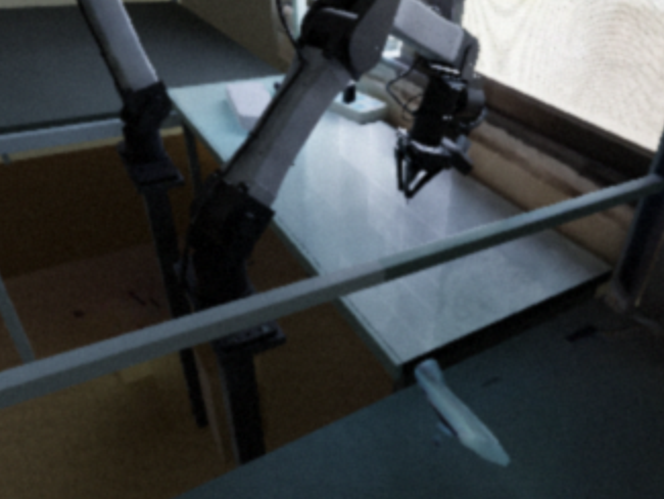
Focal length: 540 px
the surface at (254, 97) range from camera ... 131.2 centimetres.
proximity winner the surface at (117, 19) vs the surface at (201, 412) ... The surface at (117, 19).
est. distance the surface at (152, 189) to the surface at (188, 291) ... 32.0 centimetres.
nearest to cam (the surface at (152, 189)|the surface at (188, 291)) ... The surface at (188, 291).
